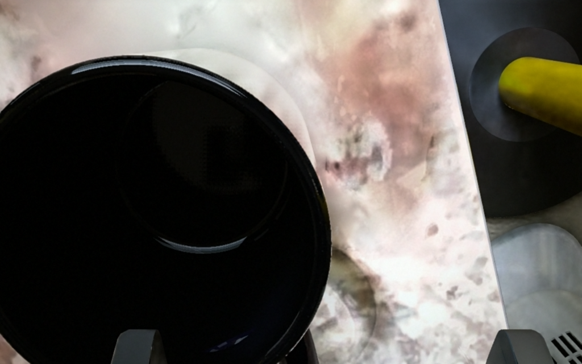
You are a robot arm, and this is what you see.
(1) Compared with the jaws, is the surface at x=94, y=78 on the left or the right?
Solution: left
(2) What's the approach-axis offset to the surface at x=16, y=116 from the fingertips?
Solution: 3.8 centimetres
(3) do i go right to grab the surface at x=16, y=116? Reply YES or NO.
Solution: NO
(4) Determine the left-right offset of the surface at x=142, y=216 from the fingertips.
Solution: 6.2 centimetres left
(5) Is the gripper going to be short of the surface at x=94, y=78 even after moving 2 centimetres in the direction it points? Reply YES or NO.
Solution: YES
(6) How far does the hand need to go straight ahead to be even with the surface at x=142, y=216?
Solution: 9.8 centimetres
